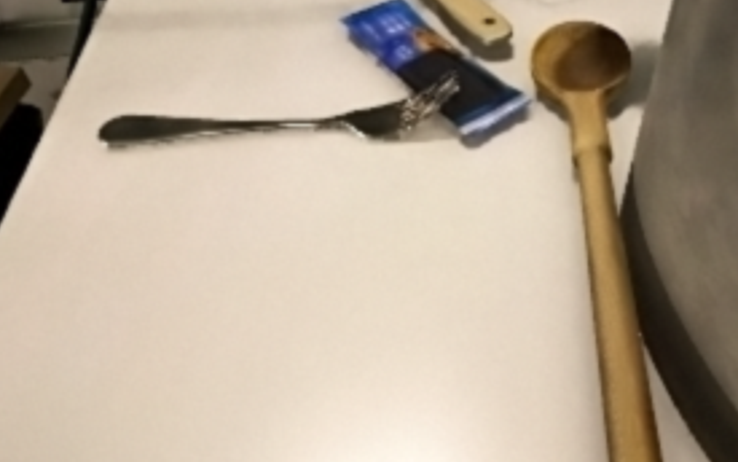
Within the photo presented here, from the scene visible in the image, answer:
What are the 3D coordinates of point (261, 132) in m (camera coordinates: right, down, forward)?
(-0.054, -0.057, 0.307)

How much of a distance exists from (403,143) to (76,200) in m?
0.154

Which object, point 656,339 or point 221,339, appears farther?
point 221,339

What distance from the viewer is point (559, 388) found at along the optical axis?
0.688ft

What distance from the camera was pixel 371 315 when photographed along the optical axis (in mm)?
238

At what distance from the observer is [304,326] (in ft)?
0.789

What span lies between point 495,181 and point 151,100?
0.659 feet

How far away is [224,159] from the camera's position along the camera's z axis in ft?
0.981

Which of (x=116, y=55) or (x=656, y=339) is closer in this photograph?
(x=656, y=339)

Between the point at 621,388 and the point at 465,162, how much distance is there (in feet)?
0.437

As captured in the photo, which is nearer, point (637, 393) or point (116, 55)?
point (637, 393)

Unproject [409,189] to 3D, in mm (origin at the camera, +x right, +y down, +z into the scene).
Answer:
(23, -23, 272)

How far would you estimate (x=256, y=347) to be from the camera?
0.239 m

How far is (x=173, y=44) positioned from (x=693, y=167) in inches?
12.87

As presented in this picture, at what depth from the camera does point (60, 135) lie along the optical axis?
0.323m

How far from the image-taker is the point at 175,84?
33.9 centimetres

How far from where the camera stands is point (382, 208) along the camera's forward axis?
26.8 centimetres
